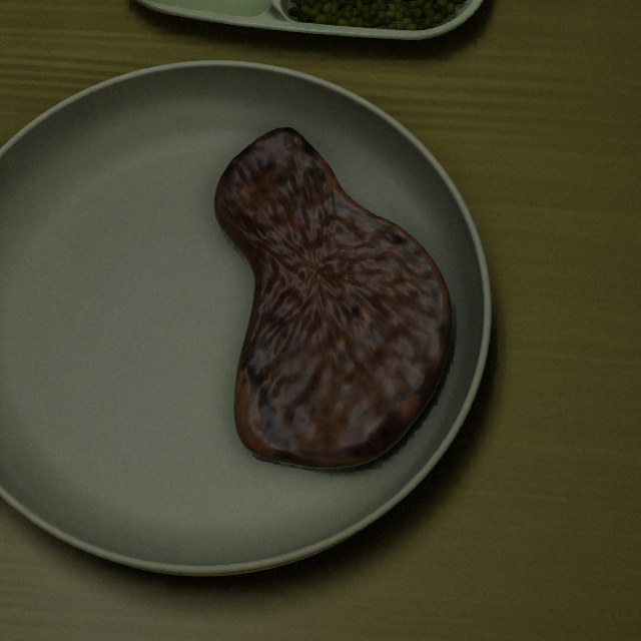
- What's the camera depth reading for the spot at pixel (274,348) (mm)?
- ~562 mm
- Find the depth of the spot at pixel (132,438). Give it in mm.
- ~560 mm
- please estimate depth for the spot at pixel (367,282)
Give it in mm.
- ~568 mm
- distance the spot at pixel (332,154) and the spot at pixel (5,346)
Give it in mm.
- ~153 mm
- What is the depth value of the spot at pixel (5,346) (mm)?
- ~575 mm
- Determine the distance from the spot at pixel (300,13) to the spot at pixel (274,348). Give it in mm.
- ~157 mm
